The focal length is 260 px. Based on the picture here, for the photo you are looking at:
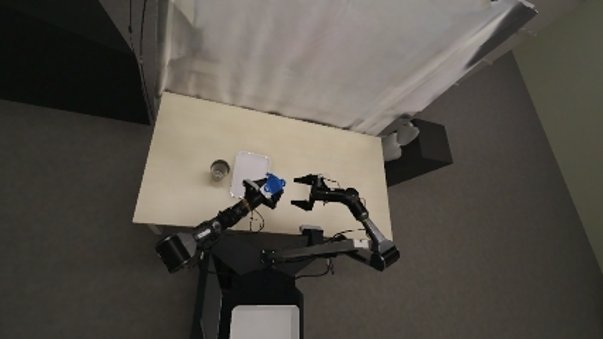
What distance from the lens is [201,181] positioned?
1241mm

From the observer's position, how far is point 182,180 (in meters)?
1.21

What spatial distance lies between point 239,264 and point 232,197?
0.32 metres

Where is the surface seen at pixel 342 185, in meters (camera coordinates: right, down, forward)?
(0.241, 0.095, 1.569)

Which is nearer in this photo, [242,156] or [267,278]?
[267,278]

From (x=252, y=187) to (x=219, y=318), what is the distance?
58.1 centimetres

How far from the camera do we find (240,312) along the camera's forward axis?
1112 millimetres

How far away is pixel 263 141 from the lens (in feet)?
4.75

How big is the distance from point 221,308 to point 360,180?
1.03 meters

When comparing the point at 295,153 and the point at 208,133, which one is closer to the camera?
the point at 208,133

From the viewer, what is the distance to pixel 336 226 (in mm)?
1466

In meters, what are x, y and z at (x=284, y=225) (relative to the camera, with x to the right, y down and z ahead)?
(-0.088, 0.286, 1.345)

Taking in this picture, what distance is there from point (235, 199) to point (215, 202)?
97 mm

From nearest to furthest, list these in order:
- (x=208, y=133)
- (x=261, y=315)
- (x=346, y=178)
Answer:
(x=261, y=315)
(x=208, y=133)
(x=346, y=178)

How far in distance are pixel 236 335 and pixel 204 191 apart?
62.9 cm

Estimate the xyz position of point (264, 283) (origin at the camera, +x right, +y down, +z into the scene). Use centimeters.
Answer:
(-16.8, 51.7, 119.7)

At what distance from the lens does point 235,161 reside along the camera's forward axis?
1332 mm

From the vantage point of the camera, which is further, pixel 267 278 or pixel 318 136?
pixel 318 136

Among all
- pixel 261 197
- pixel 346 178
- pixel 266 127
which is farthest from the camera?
pixel 346 178

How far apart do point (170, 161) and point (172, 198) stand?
182mm

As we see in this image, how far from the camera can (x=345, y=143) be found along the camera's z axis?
1683 millimetres

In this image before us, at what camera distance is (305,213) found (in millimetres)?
1414

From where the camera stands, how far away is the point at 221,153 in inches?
52.23
